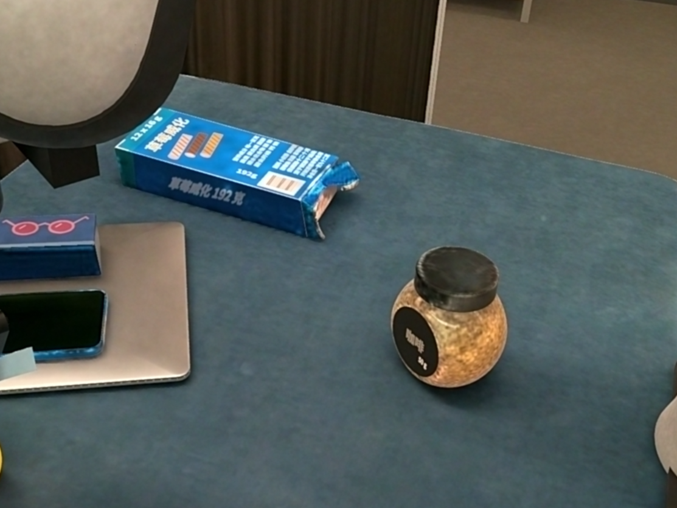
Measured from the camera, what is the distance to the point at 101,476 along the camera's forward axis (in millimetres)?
616

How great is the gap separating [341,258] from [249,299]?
10.7cm

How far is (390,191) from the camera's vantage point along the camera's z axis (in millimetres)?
949

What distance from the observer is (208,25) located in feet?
4.694

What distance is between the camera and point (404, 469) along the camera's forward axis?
2.082ft

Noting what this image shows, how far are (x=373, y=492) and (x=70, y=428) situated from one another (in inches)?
8.92

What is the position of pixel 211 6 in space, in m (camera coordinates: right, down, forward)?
(-0.203, -0.396, 1.414)

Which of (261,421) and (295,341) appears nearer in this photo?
(261,421)

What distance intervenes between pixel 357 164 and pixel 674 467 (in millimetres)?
493

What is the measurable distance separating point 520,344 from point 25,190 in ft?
1.719

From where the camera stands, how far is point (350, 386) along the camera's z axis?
2.302ft

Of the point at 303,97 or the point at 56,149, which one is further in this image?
the point at 303,97

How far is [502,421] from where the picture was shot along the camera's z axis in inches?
26.70

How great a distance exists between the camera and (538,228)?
904mm

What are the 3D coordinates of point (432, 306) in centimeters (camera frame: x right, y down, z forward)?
(7.1, 4.0, 66.5)

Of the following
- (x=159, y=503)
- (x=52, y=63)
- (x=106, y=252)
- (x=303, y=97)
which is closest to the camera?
(x=52, y=63)

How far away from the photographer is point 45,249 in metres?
0.751
